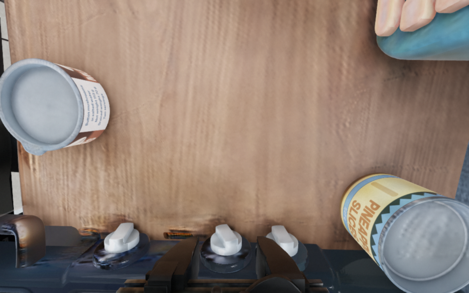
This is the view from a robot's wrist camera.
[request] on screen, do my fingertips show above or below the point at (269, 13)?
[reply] below
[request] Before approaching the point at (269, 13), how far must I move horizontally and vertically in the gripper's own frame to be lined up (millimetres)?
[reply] 33 mm to the right / 183 mm up
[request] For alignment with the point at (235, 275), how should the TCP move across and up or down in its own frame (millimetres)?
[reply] 6 mm to the right / 22 mm down
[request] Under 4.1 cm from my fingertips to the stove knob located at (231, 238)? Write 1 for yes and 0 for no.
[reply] 1
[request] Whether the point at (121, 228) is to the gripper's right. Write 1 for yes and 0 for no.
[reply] 0
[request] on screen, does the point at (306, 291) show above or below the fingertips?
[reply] below
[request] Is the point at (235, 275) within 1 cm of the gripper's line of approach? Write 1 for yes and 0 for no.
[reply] 0
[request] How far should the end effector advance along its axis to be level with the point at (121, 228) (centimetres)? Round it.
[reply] ~4 cm
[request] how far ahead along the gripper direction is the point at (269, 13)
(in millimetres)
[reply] ~8 mm
